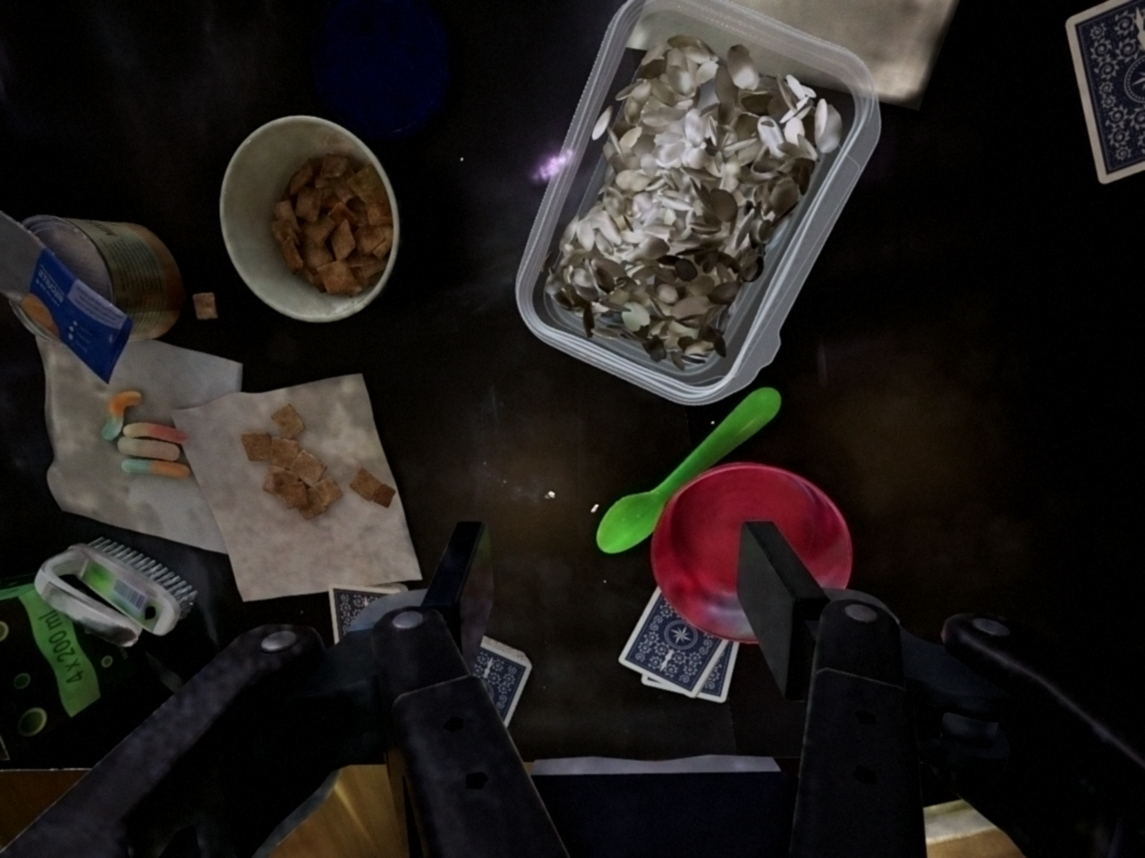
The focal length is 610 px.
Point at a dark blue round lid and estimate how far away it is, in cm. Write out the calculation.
Position in the image: (374, 47)
Edge pixels: (313, 70), (452, 70)
Size in pixels = 452 - 313 = 139 px
True size: about 9.1 cm
Distance = focal length * true size / size in pixels = 610 * 9.1 / 139 = 39.9 cm
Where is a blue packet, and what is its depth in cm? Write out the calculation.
Position in the image: (71, 314)
Edge pixels: (35, 319), (74, 274)
Size in pixels = sqrt((74 - 35)^2 + (319 - 274)^2) = 60 px
True size: about 4.0 cm
Distance = focal length * true size / size in pixels = 610 * 4.0 / 60 = 40.7 cm
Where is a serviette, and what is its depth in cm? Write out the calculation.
Position in the image: (271, 549)
Edge pixels: (267, 392), (323, 591)
Size in pixels = sqrt((323 - 267)^2 + (591 - 392)^2) = 207 px
True size: about 16.4 cm
Distance = focal length * true size / size in pixels = 610 * 16.4 / 207 = 48.3 cm
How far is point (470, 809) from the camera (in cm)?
6.0
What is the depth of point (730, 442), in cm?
39.7
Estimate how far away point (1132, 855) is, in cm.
7.4
